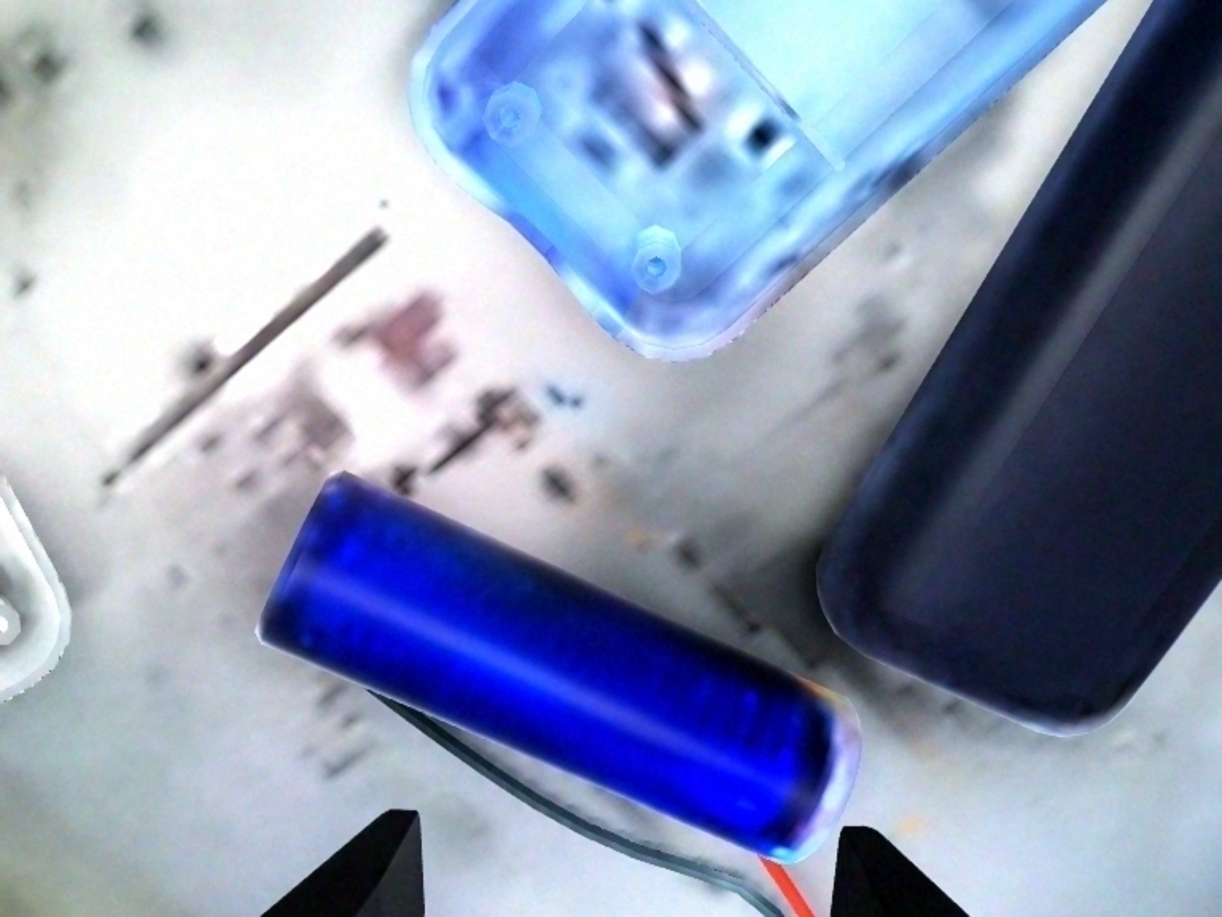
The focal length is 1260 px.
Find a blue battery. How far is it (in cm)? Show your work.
Location: (446, 588)
Edge pixels: (280, 570), (836, 822)
Size in pixels = √((836 - 280)² + (822 - 570)²) = 610 px
Actual size ≈ 6.9 cm
Depth = focal length × actual size / size in pixels = 1260 × 6.9 / 610 = 14.3 cm
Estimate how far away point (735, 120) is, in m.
0.134
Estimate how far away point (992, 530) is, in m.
0.141
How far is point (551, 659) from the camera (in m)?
0.139
